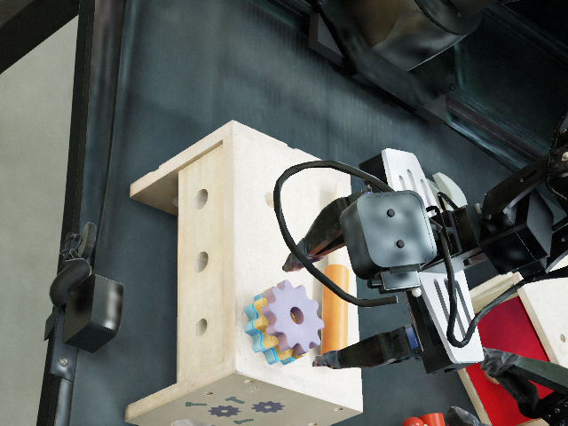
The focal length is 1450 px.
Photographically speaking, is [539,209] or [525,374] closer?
[539,209]

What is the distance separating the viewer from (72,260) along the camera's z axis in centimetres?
108.6

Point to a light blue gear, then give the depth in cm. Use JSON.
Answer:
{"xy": [251, 317], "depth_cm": 103.5}

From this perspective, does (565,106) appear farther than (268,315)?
Yes

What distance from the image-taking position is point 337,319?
107.6cm

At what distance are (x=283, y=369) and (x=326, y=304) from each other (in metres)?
0.069

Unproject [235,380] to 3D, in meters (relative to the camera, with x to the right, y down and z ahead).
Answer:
(-0.034, 0.118, 1.022)

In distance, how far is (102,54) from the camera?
1.222 m

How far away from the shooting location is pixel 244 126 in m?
1.112

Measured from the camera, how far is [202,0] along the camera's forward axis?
1338mm

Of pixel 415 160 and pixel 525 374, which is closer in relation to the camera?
pixel 415 160

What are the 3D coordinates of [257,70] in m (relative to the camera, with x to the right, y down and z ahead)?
(-0.024, -0.133, 1.356)

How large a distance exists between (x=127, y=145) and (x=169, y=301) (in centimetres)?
13.5

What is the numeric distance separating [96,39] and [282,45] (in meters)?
0.234

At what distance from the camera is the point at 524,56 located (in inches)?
67.42

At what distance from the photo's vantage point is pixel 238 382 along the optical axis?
40.36 inches

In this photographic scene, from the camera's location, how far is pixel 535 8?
170.1cm

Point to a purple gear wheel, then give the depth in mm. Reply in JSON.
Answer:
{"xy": [305, 334], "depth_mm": 1031}

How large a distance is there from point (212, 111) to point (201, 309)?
27.5 cm
